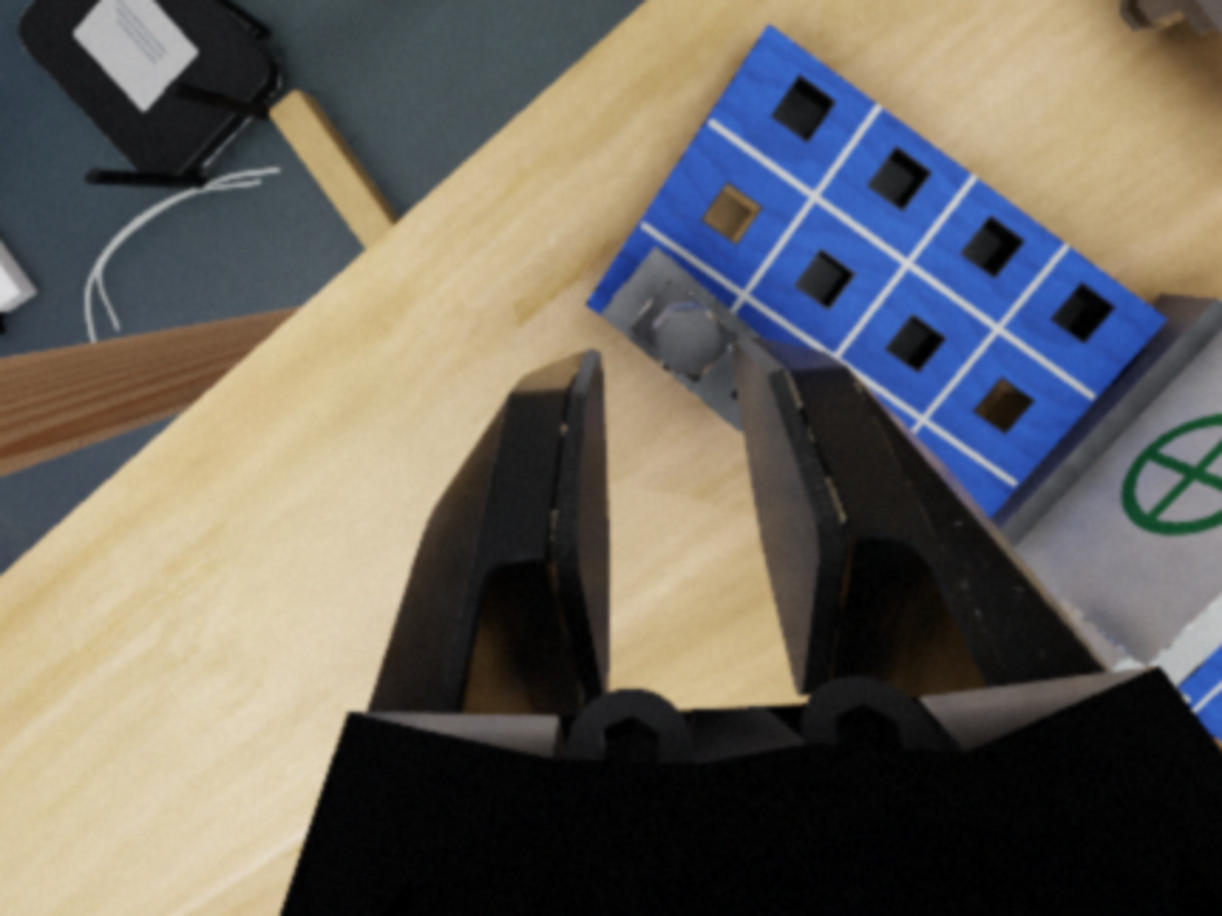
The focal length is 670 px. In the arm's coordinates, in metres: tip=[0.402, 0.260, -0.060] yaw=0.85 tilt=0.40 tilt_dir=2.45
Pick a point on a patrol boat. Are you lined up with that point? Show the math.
Patrol boat: at (650, 316)
Going straight down, the gripper lands at: (665, 350)
Offset right in the picture ≈ -0.002 m
Offset up in the picture ≈ 0.006 m
Picture right, in the arm's axes = (cos(yaw), sin(yaw)) = (cos(0.85), sin(0.85)) = (0.660, 0.751)
Picture up, in the arm's axes = (-sin(yaw), cos(yaw)) = (-0.751, 0.660)
Move = offset right × picture right + offset up × picture up = -0.002 × (0.660, 0.751) + 0.006 × (-0.751, 0.660) = (-0.006, 0.002) m
New position = tip + move = (0.402, 0.260) + (-0.006, 0.002) = (0.396, 0.262) m
Distance to move = √((-0.006)² + 0.002²) = 0.006 m
Lined up (within 0.02 m)? 0.006 < 0.02, so yes
